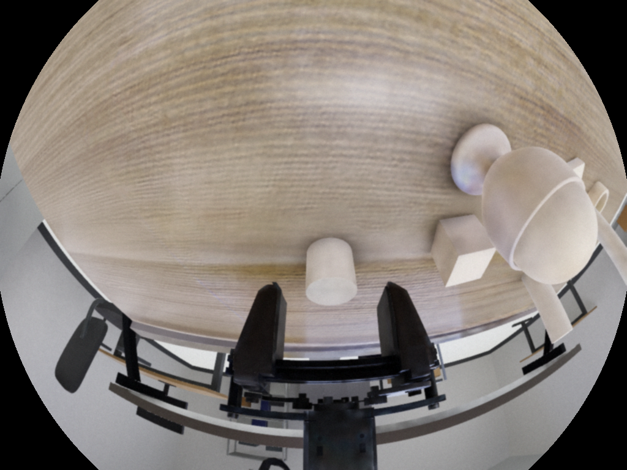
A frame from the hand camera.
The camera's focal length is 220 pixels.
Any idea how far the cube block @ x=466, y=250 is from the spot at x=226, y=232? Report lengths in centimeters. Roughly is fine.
14 centimeters

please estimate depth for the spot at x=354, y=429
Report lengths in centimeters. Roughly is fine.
6 centimeters

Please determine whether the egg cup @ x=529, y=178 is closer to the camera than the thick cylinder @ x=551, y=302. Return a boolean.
true

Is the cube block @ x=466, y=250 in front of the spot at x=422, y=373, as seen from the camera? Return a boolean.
false

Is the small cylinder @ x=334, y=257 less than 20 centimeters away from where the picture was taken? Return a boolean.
true

